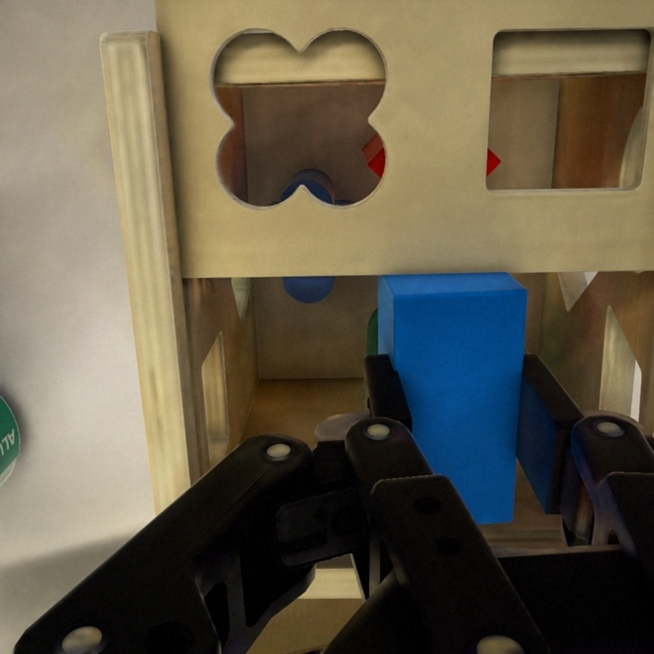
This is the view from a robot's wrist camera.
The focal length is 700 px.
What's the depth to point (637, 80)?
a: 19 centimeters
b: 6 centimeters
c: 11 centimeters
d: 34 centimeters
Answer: a: 19 centimeters
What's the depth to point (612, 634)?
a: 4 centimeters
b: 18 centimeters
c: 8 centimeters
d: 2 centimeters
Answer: c: 8 centimeters
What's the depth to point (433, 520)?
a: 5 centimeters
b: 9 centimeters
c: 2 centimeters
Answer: b: 9 centimeters
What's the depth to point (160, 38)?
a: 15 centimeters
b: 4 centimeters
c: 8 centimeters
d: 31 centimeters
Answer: a: 15 centimeters
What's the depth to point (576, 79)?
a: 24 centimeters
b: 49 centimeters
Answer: a: 24 centimeters
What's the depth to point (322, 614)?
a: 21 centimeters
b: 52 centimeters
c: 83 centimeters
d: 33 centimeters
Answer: d: 33 centimeters
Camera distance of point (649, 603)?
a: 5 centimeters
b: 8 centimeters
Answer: b: 8 centimeters
